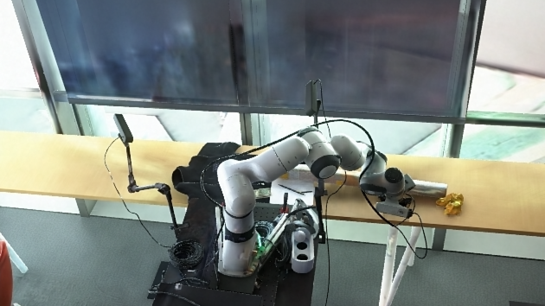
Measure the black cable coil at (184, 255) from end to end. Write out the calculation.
Real span ≈ 15.1 cm
Opposite edges: (167, 255), (203, 255)
Span in pixels = 203 - 167 = 36 px
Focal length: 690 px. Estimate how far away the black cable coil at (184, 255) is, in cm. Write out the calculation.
Distance from the camera = focal length · real span / span in pixels = 690 · 15.1 / 36 = 289.4 cm
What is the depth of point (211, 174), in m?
3.363
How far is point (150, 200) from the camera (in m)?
3.306
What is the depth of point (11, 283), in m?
3.394
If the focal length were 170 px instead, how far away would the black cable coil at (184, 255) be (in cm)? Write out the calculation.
Distance from the camera = focal length · real span / span in pixels = 170 · 15.1 / 36 = 71.3 cm
